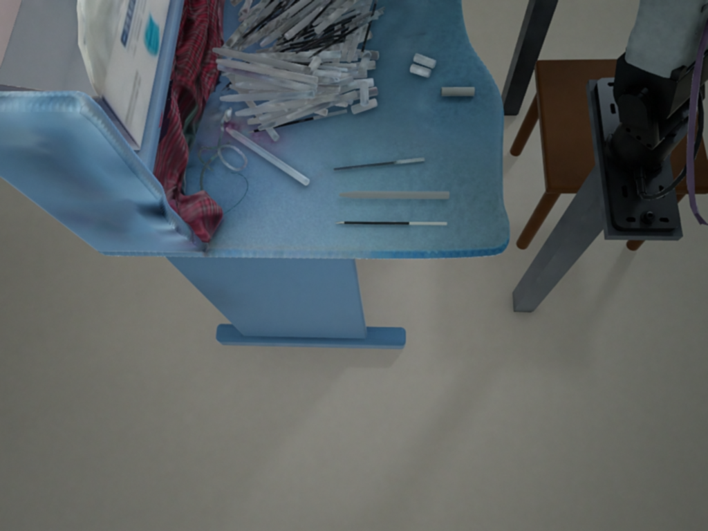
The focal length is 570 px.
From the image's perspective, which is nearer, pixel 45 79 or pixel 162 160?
pixel 45 79

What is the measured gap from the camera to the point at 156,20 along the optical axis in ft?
1.885

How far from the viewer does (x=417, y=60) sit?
2.396 ft

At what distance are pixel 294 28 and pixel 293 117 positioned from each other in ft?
0.419

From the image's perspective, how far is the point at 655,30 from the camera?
1.644 ft

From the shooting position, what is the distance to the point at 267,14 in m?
0.754

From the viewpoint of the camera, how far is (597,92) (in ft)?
2.260

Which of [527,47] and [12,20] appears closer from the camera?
[12,20]

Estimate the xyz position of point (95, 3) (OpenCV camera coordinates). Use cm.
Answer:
(-20.2, -20.5, 44.6)

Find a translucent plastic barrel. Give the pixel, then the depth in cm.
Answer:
[403,196], 66.3 cm

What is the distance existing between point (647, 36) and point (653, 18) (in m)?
0.017

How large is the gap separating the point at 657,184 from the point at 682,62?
16.8cm

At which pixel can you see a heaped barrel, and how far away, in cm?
(286, 13), 73.5 cm

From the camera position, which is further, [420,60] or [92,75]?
[420,60]

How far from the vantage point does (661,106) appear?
1.791 ft

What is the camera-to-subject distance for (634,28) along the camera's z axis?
0.519 meters

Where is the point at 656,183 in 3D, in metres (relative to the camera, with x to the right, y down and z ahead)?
(0.339, -0.092, 0.640)

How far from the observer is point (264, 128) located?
69.1 cm

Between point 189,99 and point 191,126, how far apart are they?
4.5cm
